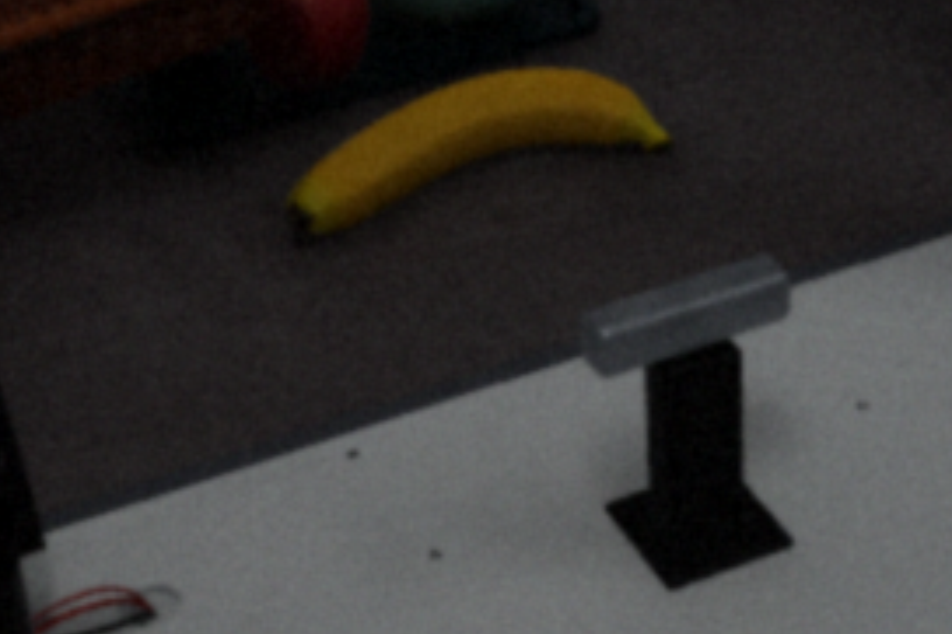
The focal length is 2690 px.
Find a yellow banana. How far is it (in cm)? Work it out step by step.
Location: (516, 110)
Opposite edges: (301, 179), (640, 99)
Apparent span = √((640 − 301)² + (179 − 99)²) = 348 px
Actual span ≈ 18.4 cm
Distance = focal length × actual span / apparent span = 2690 × 18.4 / 348 = 142.2 cm
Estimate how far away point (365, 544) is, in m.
1.15
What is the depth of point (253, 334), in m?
1.28
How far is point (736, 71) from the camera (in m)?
1.46
